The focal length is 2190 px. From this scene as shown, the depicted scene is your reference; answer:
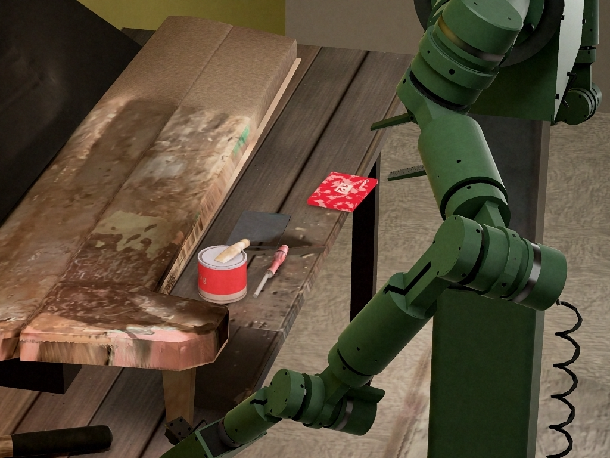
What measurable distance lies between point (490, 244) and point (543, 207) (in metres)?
0.808

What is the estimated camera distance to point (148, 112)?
365.9 cm

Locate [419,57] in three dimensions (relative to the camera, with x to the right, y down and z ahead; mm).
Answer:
(133, -199, 2554)

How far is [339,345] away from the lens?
7.962 feet

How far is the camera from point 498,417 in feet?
10.301

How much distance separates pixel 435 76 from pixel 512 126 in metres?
0.441

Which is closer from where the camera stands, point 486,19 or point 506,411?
point 486,19

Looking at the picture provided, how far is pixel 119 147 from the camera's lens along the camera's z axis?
11.583 feet

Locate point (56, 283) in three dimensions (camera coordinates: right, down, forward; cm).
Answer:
(-34.8, 7.6, 306.7)

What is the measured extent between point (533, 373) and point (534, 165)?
1.082 feet

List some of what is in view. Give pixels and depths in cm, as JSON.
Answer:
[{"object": "hammer", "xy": [92, 441], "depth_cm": 298.3}, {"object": "dark gray sheet", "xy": [254, 228], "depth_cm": 363.4}, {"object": "large brown slab", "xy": [58, 262], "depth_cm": 313.5}, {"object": "red box", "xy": [342, 193], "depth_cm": 375.1}, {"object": "pink handled screwdriver", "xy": [270, 271], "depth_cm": 346.7}]

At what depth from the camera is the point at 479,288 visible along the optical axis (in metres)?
2.324

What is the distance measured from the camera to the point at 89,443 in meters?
2.983

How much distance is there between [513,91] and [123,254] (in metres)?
0.640

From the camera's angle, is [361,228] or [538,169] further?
[361,228]

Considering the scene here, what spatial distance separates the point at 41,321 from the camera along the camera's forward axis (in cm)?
295.8

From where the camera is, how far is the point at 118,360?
9.556ft

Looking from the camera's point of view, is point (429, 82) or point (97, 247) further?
point (97, 247)
